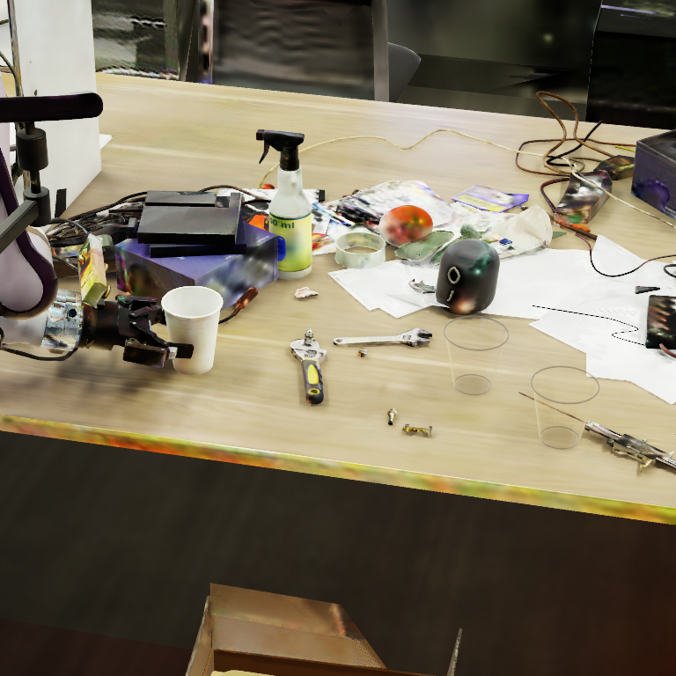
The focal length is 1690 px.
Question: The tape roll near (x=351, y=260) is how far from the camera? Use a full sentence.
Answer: The tape roll near (x=351, y=260) lies at roughly 9.1 ft from the camera.

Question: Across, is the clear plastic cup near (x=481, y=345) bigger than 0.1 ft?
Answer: Yes

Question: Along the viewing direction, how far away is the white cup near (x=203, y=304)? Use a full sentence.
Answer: The z-distance from the camera to the white cup near (x=203, y=304) is 8.2 ft.

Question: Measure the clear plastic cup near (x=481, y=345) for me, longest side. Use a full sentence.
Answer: The actual length of the clear plastic cup near (x=481, y=345) is close to 0.4 ft.

